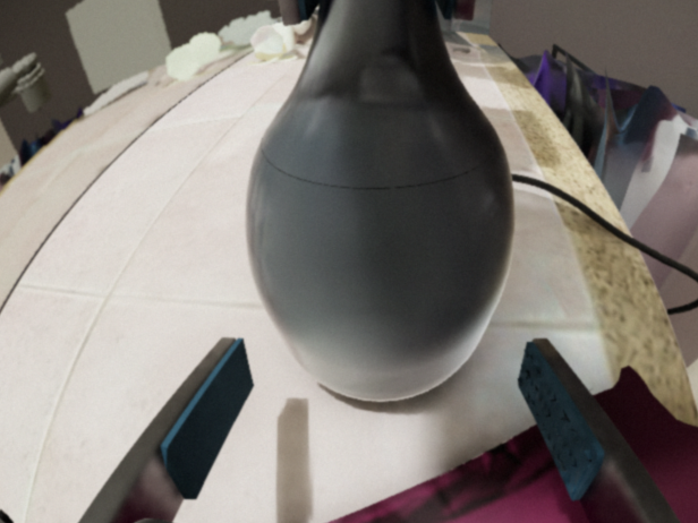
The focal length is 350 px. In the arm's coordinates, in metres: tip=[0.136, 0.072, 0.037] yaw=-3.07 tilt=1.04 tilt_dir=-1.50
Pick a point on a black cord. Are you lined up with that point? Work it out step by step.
Black cord: at (571, 202)
Spot straight below the gripper: (384, 400)
Error right in the picture: about 0.133 m
Error up in the picture: about 0.139 m
Picture right, in the arm's axes = (cos(yaw), sin(yaw)) = (cos(-3.07), sin(-3.07)) = (-0.997, -0.072)
Picture up, in the arm's axes = (-sin(yaw), cos(yaw)) = (0.072, -0.997)
Move = error right * picture right + error up * picture up = 0.133 * (-0.997, -0.072) + 0.139 * (0.072, -0.997) = (-0.123, -0.148) m
Target = tip + move = (0.136, 0.072) + (-0.123, -0.148) = (0.013, -0.076) m
Distance to move = sqrt((-0.123)^2 + (-0.148)^2) = 0.192 m
Lined up (within 0.02 m)? 0.192 >= 0.02, so no
